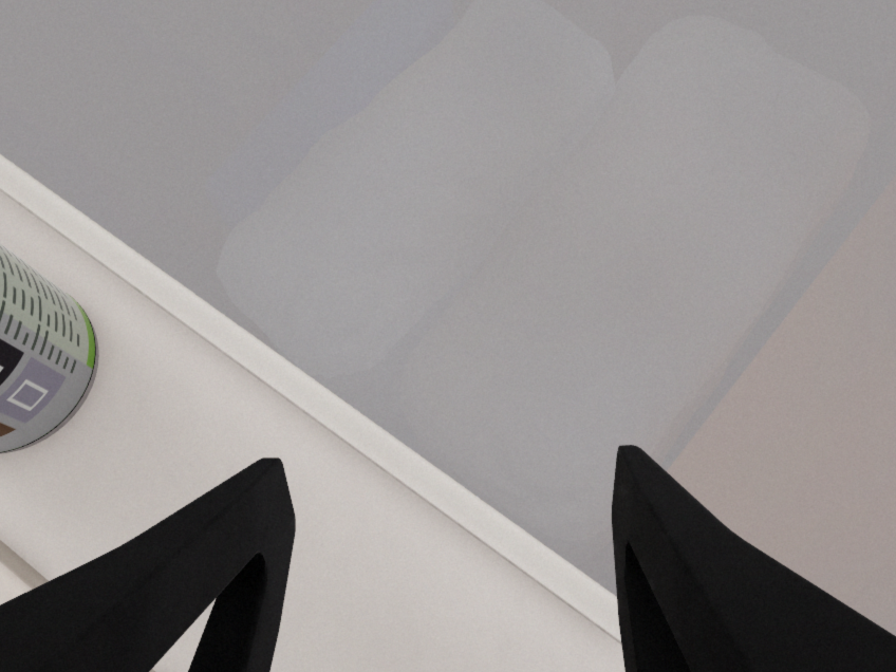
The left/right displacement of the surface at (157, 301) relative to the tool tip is 4.5 inches left.
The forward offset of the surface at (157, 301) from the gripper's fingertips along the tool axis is 6.0 inches.
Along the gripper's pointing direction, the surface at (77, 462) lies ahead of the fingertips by 4.5 inches.
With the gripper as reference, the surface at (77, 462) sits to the left.
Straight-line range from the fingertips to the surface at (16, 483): 8.5 inches.
